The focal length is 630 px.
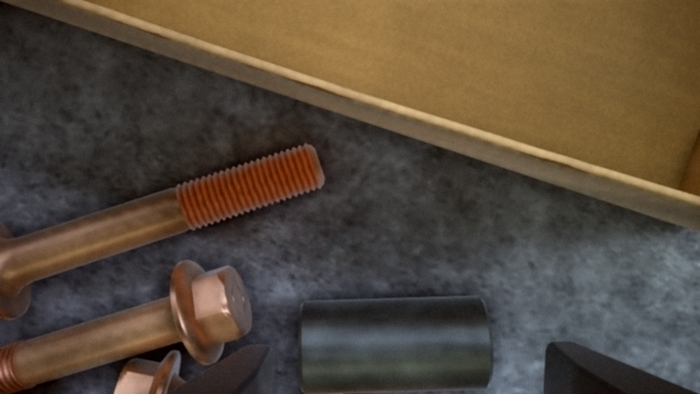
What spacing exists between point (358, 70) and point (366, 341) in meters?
0.05

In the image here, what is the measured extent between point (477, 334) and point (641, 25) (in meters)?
0.07

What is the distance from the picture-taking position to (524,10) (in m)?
0.13

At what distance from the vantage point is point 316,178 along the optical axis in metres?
0.12

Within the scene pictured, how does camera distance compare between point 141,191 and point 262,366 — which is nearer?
point 262,366

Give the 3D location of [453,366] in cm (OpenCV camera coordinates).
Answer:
(1.9, 3.1, 11.6)

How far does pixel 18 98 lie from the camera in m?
0.13

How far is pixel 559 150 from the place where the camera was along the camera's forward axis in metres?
0.13

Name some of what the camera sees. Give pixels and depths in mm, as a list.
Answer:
- copper bolt [101, 234]: 119 mm
- dark grey sleeve [439, 356]: 115 mm

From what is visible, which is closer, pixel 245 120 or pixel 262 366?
pixel 262 366

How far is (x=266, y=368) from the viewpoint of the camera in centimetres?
9.9

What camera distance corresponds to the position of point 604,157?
0.420 feet

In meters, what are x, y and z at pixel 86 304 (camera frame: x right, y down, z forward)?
(-0.056, 0.023, 0.134)

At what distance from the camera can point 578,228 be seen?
132 millimetres

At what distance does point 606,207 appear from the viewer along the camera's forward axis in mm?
132

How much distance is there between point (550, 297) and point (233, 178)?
0.07m

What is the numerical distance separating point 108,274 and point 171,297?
2.7cm

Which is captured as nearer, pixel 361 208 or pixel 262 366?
pixel 262 366
